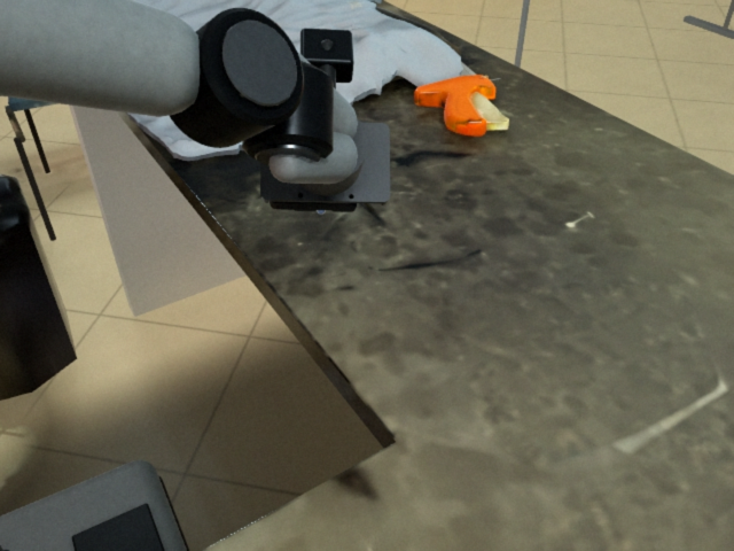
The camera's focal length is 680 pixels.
Query: Relative to the camera, is the orange tagging gun at (461, 91) farther off than pixel (295, 116)? Write 1 for yes and 0 for no.
Result: 1
Query: What's the range from the camera to pixel (231, 92)? No need to be exact.
Result: Roughly 35 centimetres.
Query: Given 60 centimetres, is pixel (309, 15) nearer the camera than that? Write 1 for yes and 0 for no.
Result: 0
Query: quick check: pixel (457, 61) or pixel (330, 171) closer to cam?
Result: Pixel (330, 171).
Query: Depth to pixel (249, 85), please. No need to be exact.
Result: Approximately 36 centimetres.
Query: How far off is pixel (349, 204) from whoever took this picture? No need to be exact.
Result: Maybe 55 centimetres.
